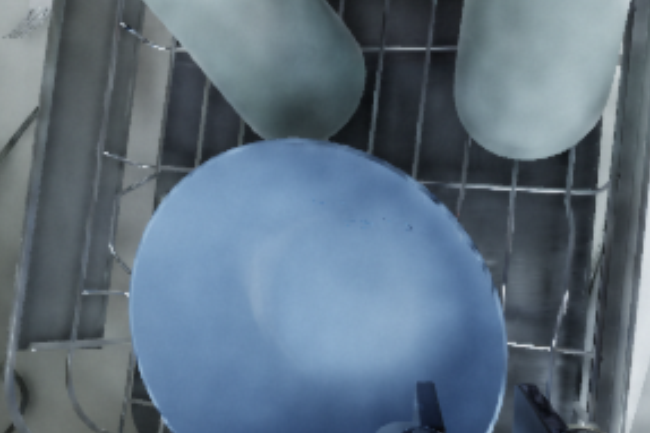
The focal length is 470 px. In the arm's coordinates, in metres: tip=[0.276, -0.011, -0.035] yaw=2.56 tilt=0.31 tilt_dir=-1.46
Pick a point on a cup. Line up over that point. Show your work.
Cup: at (562, 69)
Going straight down, the gripper lands at: (475, 386)
Error right in the image ≈ 0.034 m
Error up in the image ≈ 0.134 m
Image right, in the arm's axes = (cos(yaw), sin(yaw)) = (cos(2.56), sin(2.56)) = (-0.836, 0.549)
Image up, in the arm's axes = (-sin(yaw), cos(yaw)) = (-0.549, -0.836)
Move = error right × image right + error up × image up = 0.034 × (-0.836, 0.549) + 0.134 × (-0.549, -0.836) = (-0.102, -0.093) m
Goal = tip + move = (0.276, -0.011) + (-0.102, -0.093) = (0.174, -0.104) m
Distance to move = √((-0.102)² + (-0.093)²) = 0.138 m
Lined up before moving (within 0.02 m)? 0.138 ≥ 0.02, so no
